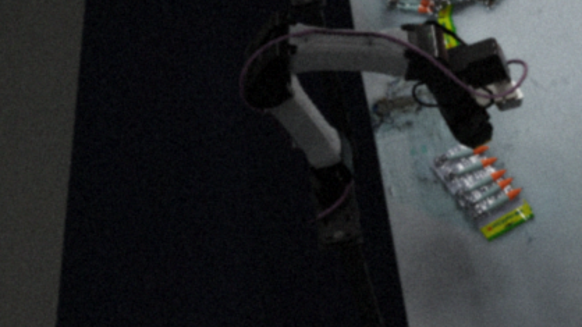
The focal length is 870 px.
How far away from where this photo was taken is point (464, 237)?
155.3cm

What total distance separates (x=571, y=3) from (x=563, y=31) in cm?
8.3

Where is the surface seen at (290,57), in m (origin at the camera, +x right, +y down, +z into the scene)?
(-0.001, -0.155, 1.273)

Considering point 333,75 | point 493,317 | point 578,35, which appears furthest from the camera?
point 333,75

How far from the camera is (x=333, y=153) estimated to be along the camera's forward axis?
1477mm

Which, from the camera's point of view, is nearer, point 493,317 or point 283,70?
point 283,70

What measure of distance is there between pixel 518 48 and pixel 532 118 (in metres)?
0.188

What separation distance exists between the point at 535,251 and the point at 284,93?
0.542 m

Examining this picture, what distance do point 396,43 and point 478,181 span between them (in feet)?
1.373

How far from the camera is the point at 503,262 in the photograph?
1.509 m

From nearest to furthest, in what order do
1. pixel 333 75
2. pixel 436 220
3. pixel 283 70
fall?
pixel 283 70 → pixel 436 220 → pixel 333 75

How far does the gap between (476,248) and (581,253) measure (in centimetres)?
17.9

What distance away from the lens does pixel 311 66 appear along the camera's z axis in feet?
4.248

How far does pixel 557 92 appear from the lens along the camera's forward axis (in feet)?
5.555

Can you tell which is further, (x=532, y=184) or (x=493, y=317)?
(x=532, y=184)

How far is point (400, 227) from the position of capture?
5.224 ft

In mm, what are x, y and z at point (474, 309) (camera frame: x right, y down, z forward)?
(311, 248, 1471)

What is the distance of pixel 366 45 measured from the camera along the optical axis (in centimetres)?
128.0

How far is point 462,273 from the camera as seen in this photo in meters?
1.513

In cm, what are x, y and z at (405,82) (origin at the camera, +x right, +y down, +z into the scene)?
(23.7, -16.7, 178.6)

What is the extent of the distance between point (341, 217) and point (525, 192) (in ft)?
1.117

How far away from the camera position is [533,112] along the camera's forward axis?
167.8 centimetres
